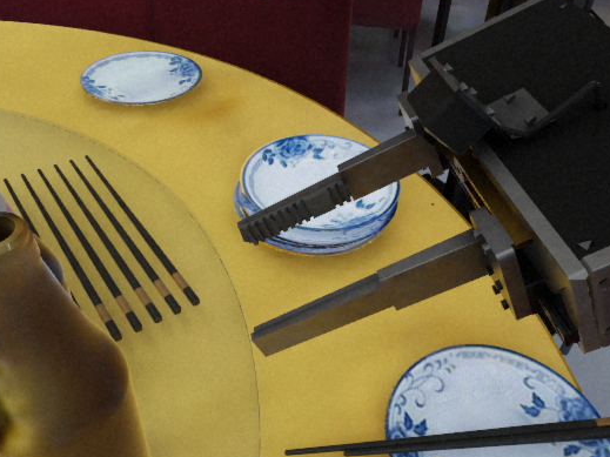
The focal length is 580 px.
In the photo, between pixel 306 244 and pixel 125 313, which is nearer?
pixel 125 313

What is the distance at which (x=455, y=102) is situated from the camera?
0.668 feet

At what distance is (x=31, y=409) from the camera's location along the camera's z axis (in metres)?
0.262

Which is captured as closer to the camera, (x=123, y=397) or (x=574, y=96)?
(x=574, y=96)

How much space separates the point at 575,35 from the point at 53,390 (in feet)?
0.907

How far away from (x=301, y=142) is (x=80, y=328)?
427 millimetres

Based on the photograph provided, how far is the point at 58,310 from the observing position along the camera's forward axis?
0.257m

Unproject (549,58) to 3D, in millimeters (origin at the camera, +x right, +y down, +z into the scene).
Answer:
(104, -73, 244)

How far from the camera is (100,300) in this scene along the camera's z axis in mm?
492

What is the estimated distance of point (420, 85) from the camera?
220mm

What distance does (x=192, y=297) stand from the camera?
497 mm

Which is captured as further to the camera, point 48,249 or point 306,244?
point 306,244

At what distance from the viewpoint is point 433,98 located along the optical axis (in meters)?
0.210

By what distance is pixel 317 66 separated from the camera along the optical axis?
4.039ft

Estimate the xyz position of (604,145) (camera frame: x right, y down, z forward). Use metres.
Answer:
(0.104, -0.029, 0.198)

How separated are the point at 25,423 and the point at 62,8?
1.277 m

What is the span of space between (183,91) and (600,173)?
695 millimetres
